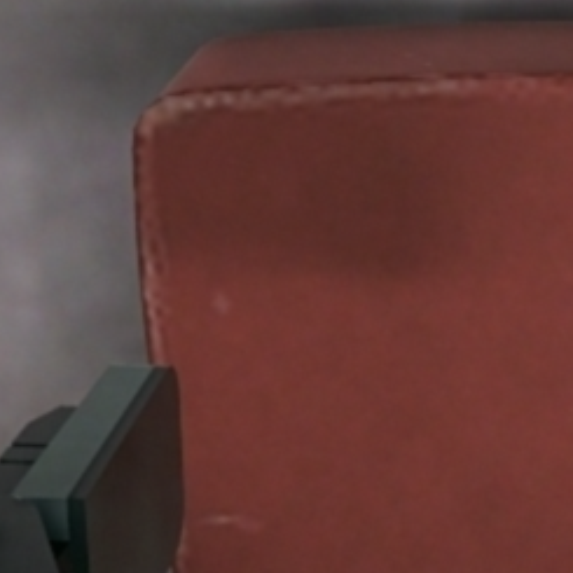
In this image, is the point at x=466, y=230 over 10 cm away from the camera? Yep.
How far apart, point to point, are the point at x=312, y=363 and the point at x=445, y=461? 2.8 cm.
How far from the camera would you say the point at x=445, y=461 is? 23.3 cm.
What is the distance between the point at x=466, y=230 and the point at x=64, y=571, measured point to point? 11.4 cm.
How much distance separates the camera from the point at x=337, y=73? 21.8 cm.
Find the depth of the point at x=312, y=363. 22.9 cm.
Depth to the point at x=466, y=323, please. 22.4 cm.
